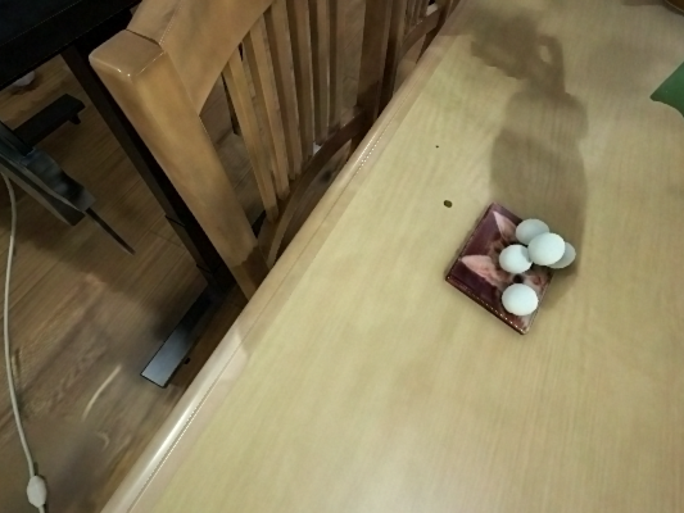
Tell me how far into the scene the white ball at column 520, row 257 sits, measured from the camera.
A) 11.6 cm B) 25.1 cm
B) 25.1 cm
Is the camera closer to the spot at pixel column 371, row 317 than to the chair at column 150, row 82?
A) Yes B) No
B) No
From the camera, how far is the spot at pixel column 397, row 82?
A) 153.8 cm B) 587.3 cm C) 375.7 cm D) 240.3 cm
A) 153.8 cm
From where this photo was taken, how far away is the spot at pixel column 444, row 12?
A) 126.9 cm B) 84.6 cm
B) 84.6 cm
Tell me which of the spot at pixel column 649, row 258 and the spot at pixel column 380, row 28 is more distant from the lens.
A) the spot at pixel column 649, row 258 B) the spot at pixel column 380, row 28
B) the spot at pixel column 380, row 28
